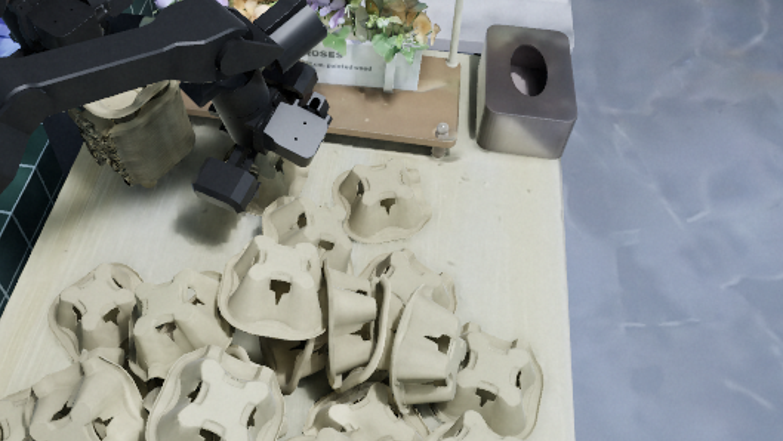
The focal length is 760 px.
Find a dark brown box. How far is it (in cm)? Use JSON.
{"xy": [515, 105], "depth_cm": 90.7}
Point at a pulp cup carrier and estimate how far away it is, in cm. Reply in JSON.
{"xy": [358, 302], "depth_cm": 70.2}
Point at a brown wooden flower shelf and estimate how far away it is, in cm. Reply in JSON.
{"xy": [427, 117], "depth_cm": 94.2}
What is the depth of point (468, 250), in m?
0.863
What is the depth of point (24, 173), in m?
1.353
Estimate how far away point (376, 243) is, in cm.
86.7
